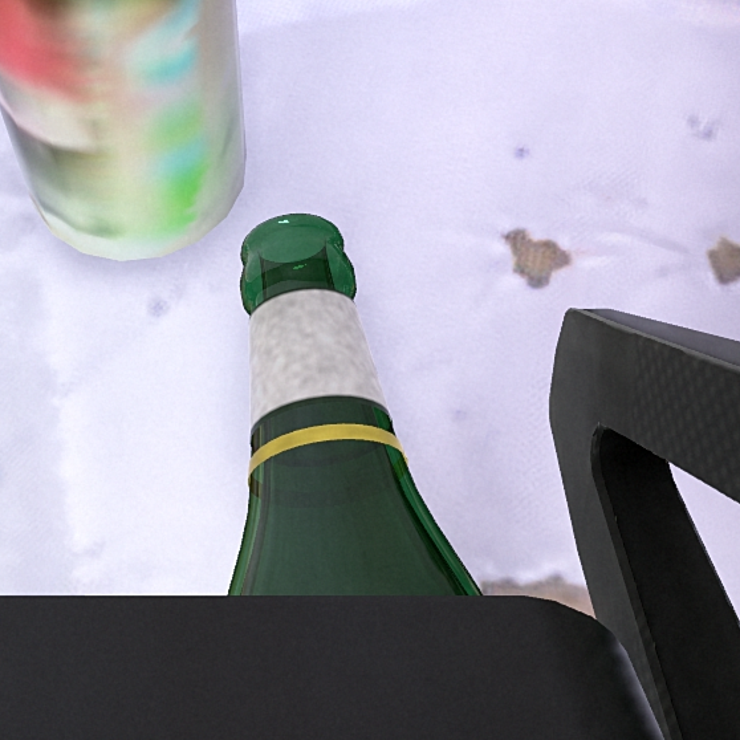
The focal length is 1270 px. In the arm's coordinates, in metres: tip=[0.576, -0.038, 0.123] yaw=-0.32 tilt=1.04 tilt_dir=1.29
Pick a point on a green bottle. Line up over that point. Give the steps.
Green bottle: pixel (303, 533)
Going straight down, the gripper lands at: (252, 690)
Gap right in the picture ≈ 0.012 m
Gap up in the picture ≈ 0.031 m
Picture right, in the arm's axes = (cos(yaw), sin(yaw)) = (cos(-0.32), sin(-0.32)) = (0.949, -0.315)
Picture up, in the arm's axes = (-sin(yaw), cos(yaw)) = (0.315, 0.949)
Move = gap right × picture right + gap up × picture up = 0.012 × (0.949, -0.315) + 0.031 × (0.315, 0.949) = (0.021, 0.026) m
New position = tip + move = (0.576, -0.038) + (0.021, 0.026) = (0.597, -0.012) m
Distance to move = √(0.021² + 0.026²) = 0.033 m
Lined up before moving (within 0.02 m)? 0.033 ≥ 0.02, so no
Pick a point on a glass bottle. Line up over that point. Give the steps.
Glass bottle: pixel (139, 121)
Going straight down, the gripper lands at: (252, 690)
Gap right in the picture ≈ -0.023 m
Gap up in the picture ≈ 0.132 m
Picture right, in the arm's axes = (cos(yaw), sin(yaw)) = (cos(-0.32), sin(-0.32)) = (0.949, -0.315)
Picture up, in the arm's axes = (-sin(yaw), cos(yaw)) = (0.315, 0.949)
Move = gap right × picture right + gap up × picture up = -0.023 × (0.949, -0.315) + 0.132 × (0.315, 0.949) = (0.020, 0.133) m
New position = tip + move = (0.576, -0.038) + (0.020, 0.133) = (0.596, 0.095) m
Distance to move = √(0.020² + 0.133²) = 0.134 m
Lined up before moving (within 0.02 m)? 0.134 ≥ 0.02, so no
